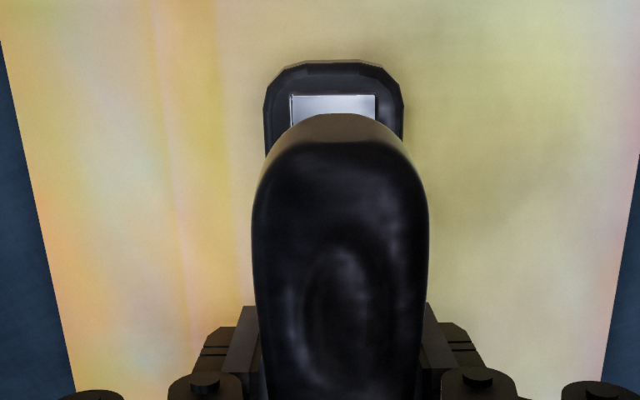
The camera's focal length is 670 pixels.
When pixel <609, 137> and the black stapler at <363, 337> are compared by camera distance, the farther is pixel <609, 137>.
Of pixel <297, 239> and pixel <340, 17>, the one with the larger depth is pixel <340, 17>.
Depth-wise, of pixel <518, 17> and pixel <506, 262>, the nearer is pixel <518, 17>.
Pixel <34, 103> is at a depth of 6.1 inches.
